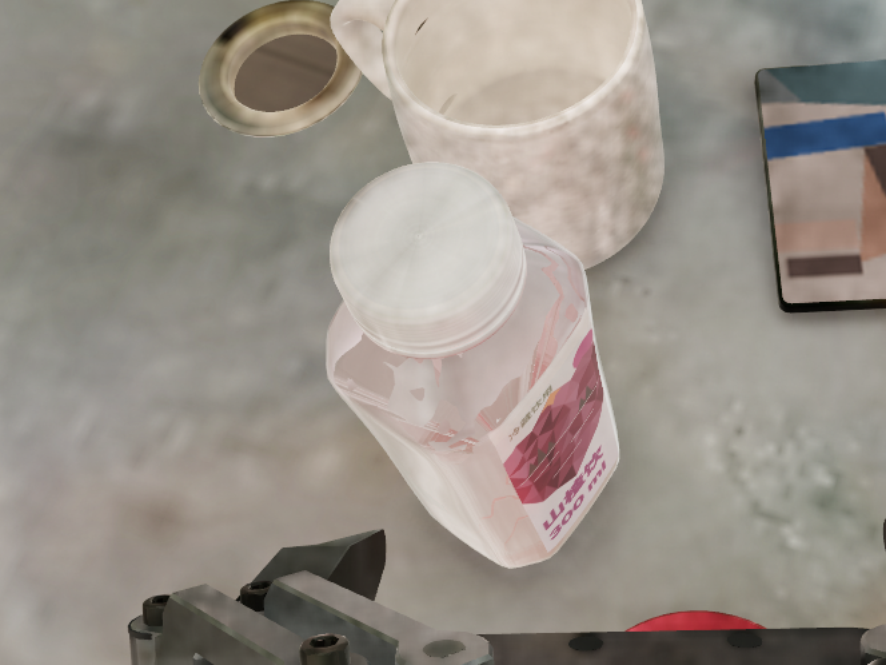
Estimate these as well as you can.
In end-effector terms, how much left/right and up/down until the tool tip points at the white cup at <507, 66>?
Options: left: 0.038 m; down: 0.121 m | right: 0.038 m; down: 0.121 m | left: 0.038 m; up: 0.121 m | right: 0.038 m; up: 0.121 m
left: 0.038 m; up: 0.121 m
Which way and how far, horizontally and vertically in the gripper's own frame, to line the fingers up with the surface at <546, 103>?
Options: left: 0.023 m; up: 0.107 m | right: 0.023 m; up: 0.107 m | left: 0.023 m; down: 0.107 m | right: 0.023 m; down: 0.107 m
left: 0.023 m; up: 0.107 m
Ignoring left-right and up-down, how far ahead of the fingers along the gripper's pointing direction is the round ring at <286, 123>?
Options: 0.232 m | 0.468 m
0.232 m
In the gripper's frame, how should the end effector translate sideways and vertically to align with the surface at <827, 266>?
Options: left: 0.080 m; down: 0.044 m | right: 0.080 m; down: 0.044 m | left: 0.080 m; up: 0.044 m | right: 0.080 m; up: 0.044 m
right: 0.080 m; up: 0.044 m
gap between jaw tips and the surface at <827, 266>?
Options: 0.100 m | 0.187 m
0.187 m
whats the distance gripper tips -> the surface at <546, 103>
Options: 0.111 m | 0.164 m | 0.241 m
0.241 m
